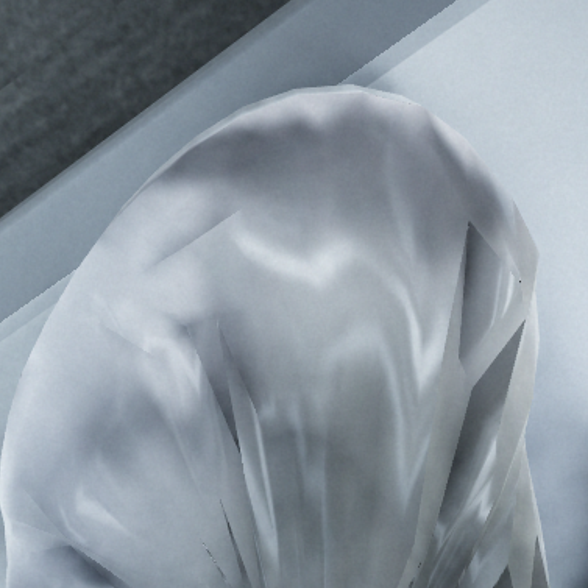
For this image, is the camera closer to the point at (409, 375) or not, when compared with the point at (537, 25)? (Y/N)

Y

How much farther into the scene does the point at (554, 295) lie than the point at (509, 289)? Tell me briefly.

The point at (554, 295) is farther by 2.0 in.

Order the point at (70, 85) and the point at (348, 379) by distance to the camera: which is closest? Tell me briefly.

The point at (348, 379), it seems.

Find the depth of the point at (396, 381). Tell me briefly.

Its depth is about 3.0 in.

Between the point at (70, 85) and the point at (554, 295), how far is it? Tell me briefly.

~24.1 in

